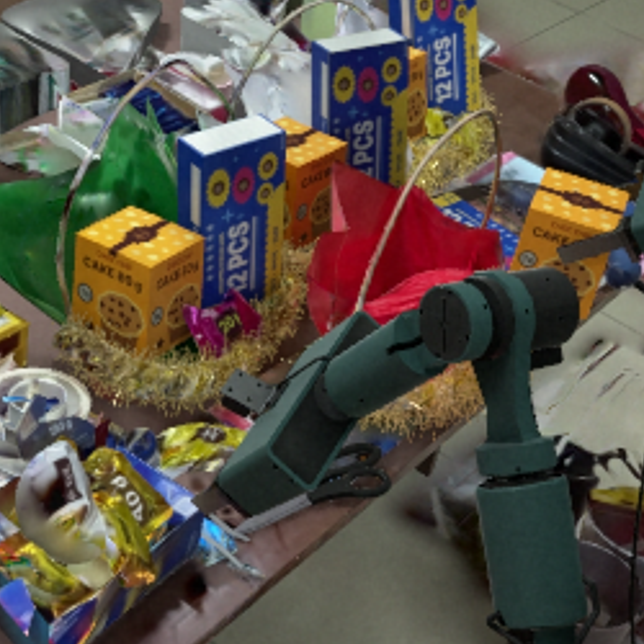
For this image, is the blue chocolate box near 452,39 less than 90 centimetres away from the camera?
no

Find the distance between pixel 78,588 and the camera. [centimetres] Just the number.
107

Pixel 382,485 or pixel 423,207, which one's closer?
pixel 382,485

